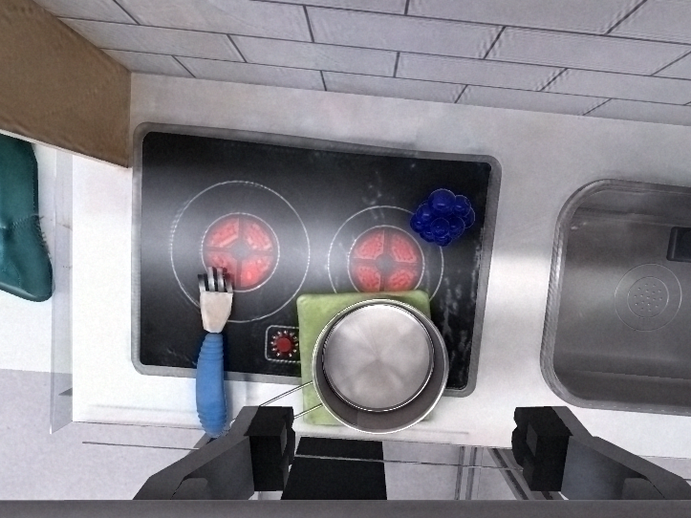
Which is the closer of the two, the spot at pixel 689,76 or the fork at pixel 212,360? spot at pixel 689,76
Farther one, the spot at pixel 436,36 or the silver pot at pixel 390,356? silver pot at pixel 390,356
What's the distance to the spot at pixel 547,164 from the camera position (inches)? 12.5
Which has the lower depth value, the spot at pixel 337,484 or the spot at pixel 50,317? spot at pixel 337,484
